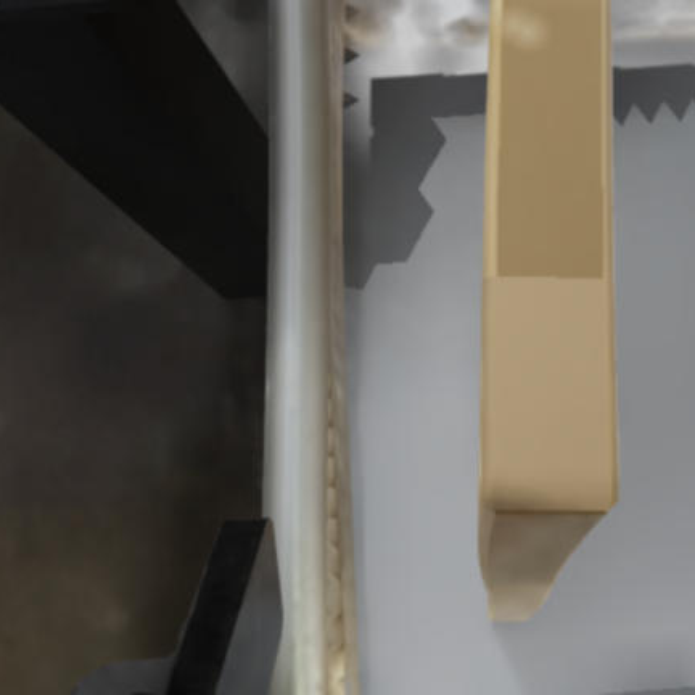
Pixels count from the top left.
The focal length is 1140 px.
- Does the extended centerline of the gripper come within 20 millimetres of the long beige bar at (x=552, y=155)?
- No.
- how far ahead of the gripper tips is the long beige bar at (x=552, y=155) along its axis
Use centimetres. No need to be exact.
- Approx. 3 centimetres.
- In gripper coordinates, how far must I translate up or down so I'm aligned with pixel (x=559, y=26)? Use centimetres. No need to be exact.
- It's 7 centimetres up.
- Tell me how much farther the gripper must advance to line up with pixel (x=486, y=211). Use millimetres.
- I'd say 22 millimetres.
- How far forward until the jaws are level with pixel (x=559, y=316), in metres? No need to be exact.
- Close to 0.01 metres.
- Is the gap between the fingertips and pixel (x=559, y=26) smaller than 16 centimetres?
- Yes.
